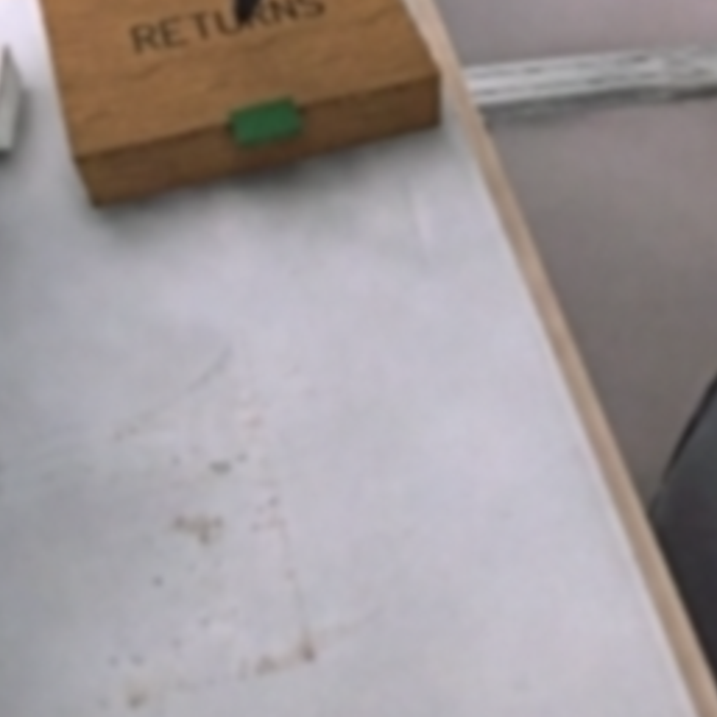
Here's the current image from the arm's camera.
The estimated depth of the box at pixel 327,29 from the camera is 55 centimeters.
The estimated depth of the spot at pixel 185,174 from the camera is 54 centimeters.
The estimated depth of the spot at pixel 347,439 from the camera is 44 centimeters.
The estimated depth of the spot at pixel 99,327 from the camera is 49 centimeters.
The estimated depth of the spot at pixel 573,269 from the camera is 131 centimeters.
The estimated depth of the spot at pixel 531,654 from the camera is 37 centimeters.
